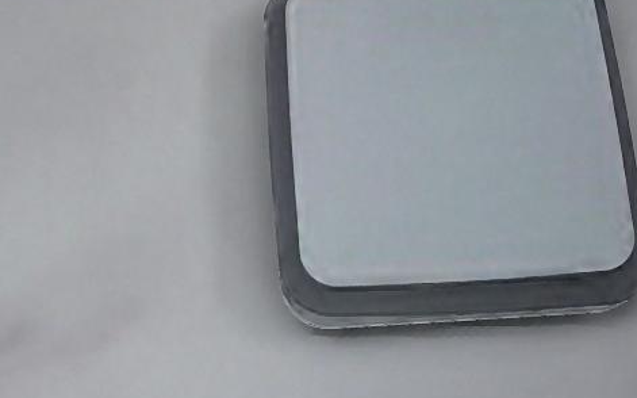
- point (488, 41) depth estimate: 0.353 m
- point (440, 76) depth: 0.348 m
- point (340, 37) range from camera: 0.351 m
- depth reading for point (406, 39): 0.352 m
